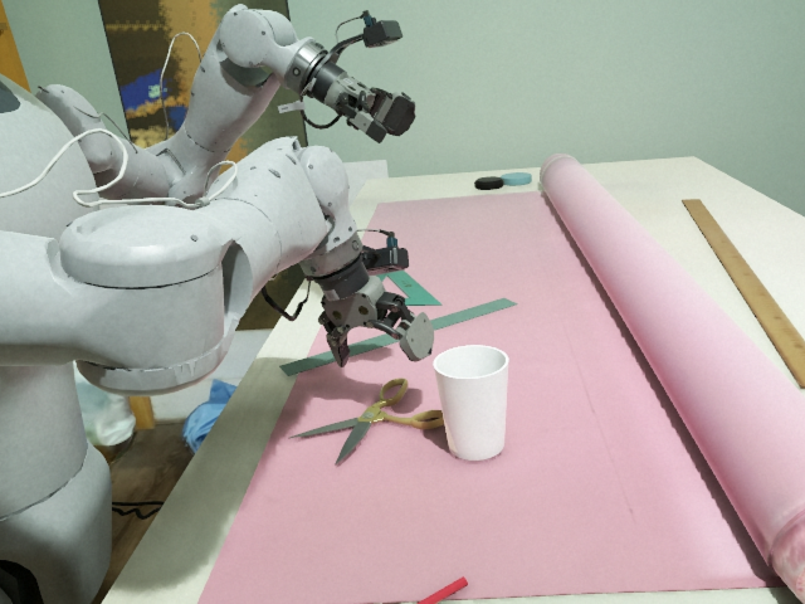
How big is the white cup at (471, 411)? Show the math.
True span ≈ 13.0 cm
Edge pixels: (471, 344), (471, 460)
Apparent span = 460 - 344 = 116 px
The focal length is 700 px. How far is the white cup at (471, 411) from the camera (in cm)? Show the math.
Depth = focal length * true span / apparent span = 700 * 13.0 / 116 = 78.4 cm
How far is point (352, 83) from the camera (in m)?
1.009
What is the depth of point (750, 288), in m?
1.194
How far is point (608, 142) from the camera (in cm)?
235.6
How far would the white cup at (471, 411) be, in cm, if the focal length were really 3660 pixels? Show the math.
Depth = focal length * true span / apparent span = 3660 * 13.0 / 116 = 410.2 cm
